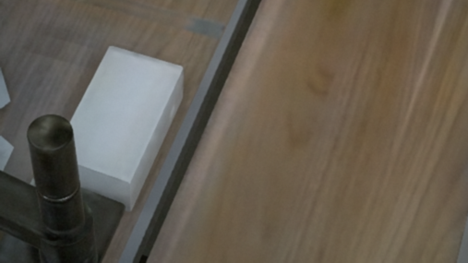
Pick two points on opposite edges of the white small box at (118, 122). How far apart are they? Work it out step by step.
Real size ~ 8.6 cm
Opposite edges: (78, 104), (162, 142)
Size in pixels = sqrt((162 - 78)**2 + (142 - 104)**2) = 92 px
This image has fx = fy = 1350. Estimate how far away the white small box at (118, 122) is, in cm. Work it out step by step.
Distance = focal length * real size / size in pixels = 1350 * 8.6 / 92 = 126.2 cm
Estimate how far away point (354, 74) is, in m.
1.280
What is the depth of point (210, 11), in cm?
136.8
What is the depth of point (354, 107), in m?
1.254
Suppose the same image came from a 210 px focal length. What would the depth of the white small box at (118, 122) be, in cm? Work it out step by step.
Distance = focal length * real size / size in pixels = 210 * 8.6 / 92 = 19.6 cm
